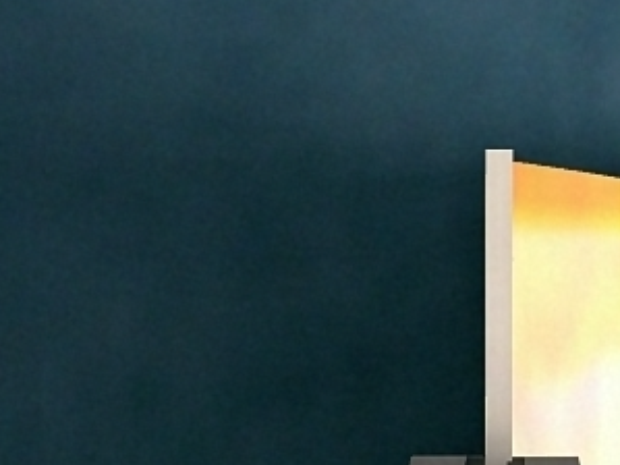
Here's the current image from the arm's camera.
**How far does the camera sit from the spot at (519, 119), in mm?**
236 millimetres

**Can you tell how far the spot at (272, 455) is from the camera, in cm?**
21.6 centimetres

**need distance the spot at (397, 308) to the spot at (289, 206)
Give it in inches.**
0.9 inches

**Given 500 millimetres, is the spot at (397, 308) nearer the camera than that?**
yes

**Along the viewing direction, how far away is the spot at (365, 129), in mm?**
221 millimetres

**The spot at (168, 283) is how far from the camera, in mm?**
206 millimetres

